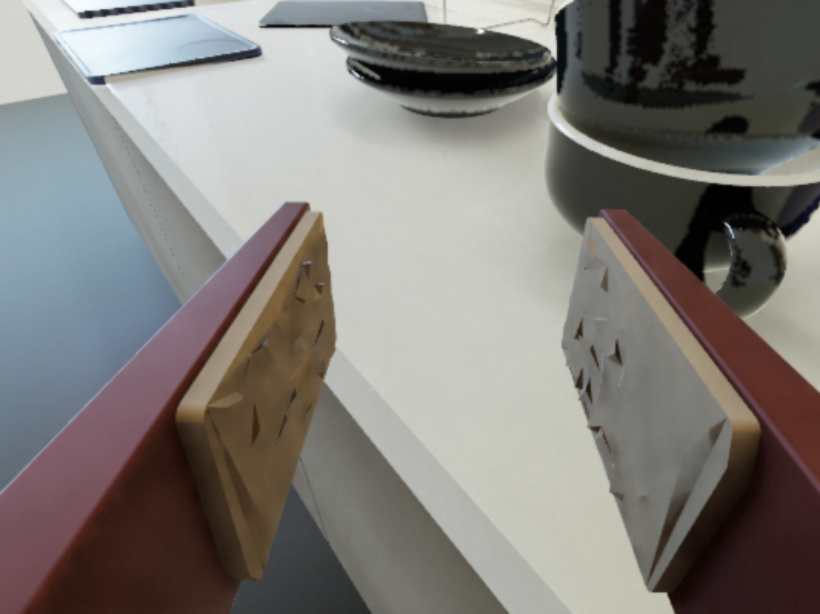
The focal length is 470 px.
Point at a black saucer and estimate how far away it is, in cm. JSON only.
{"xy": [500, 57], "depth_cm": 35.4}
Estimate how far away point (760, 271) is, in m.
0.128
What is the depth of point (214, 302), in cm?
4.3
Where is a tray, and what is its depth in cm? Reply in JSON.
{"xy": [128, 57], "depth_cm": 42.2}
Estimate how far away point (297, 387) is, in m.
0.054
